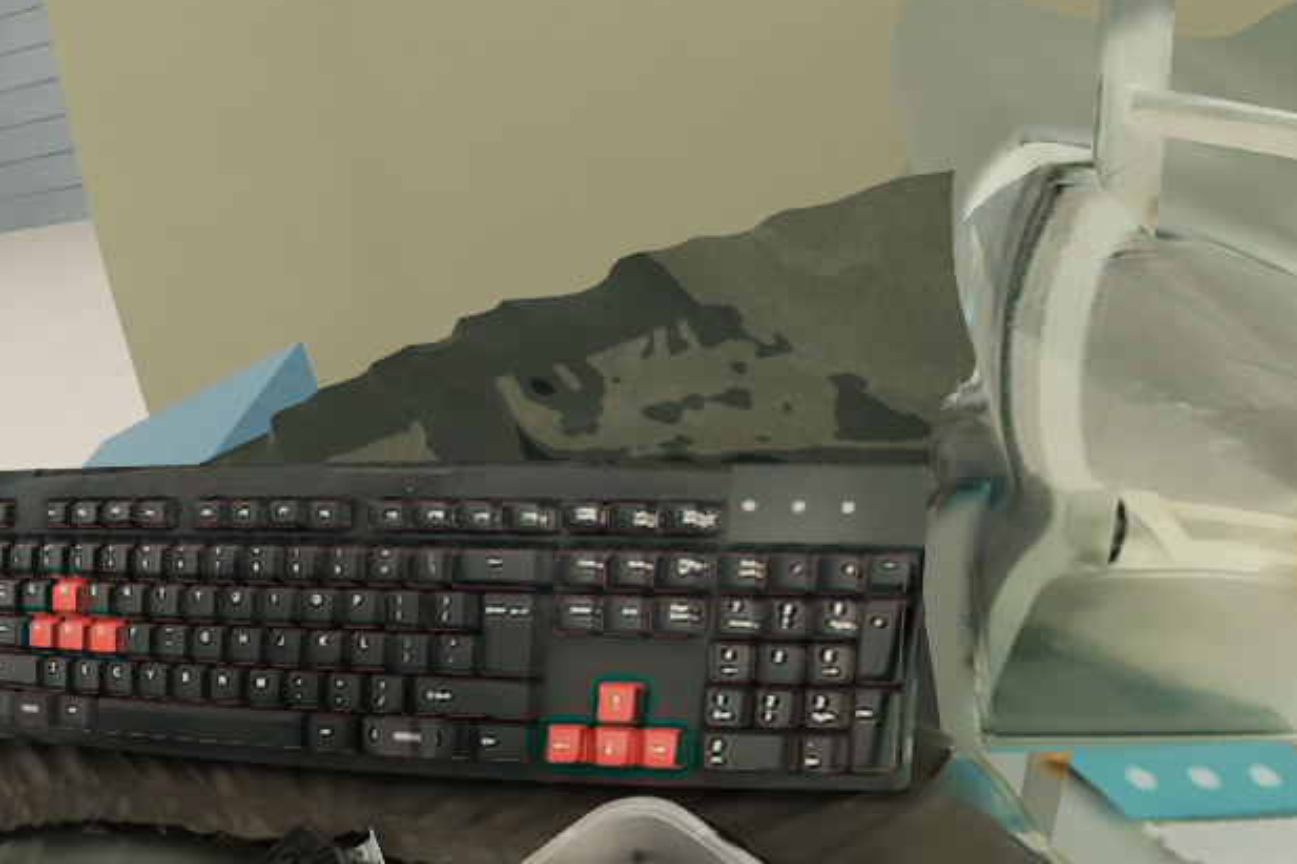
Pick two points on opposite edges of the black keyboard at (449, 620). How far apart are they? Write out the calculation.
True size ≈ 12.8 cm
Endpoints: (447, 775), (453, 460)
Size in pixels = √((453 − 447)² + (775 − 460)²) = 315 px
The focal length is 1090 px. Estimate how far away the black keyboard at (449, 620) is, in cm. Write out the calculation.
Distance = focal length × true size / size in pixels = 1090 × 12.8 / 315 = 44.3 cm
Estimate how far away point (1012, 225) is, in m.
0.367
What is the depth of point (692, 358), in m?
0.517
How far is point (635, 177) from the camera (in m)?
0.829
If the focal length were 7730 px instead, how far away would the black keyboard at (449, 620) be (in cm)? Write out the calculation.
Distance = focal length × true size / size in pixels = 7730 × 12.8 / 315 = 314.1 cm
